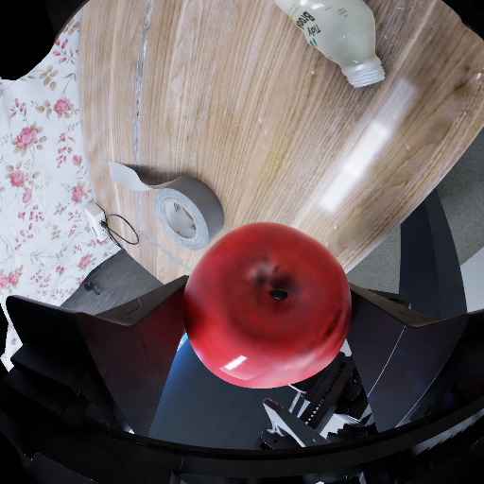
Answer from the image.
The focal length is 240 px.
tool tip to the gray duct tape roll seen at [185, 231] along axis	33.5 centimeters
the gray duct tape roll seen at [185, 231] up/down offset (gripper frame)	down 6.6 centimeters
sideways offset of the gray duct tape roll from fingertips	left 12.5 centimeters
